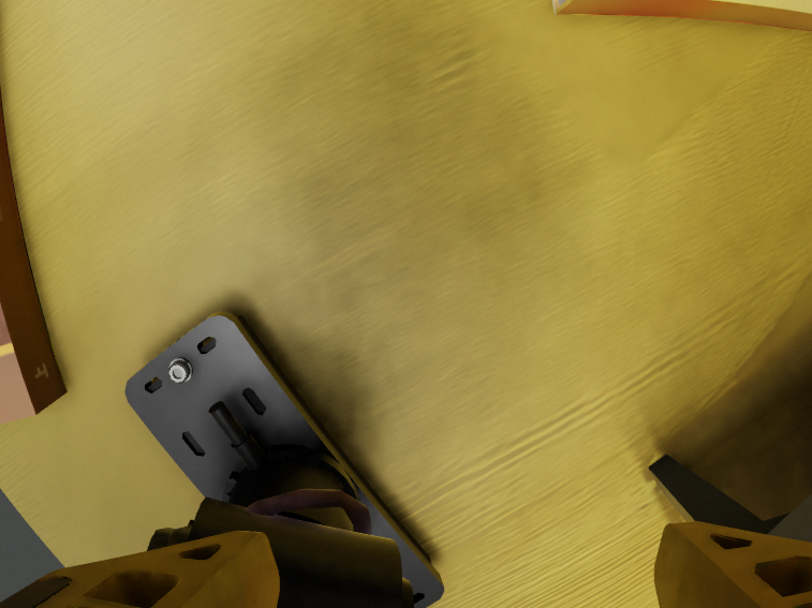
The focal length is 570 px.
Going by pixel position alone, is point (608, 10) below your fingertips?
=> No.
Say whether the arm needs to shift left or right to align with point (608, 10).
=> Should be right.
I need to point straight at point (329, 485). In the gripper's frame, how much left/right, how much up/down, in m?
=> You'd move 0.061 metres to the left and 0.094 metres down.
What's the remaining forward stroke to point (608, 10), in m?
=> Something like 0.245 metres.
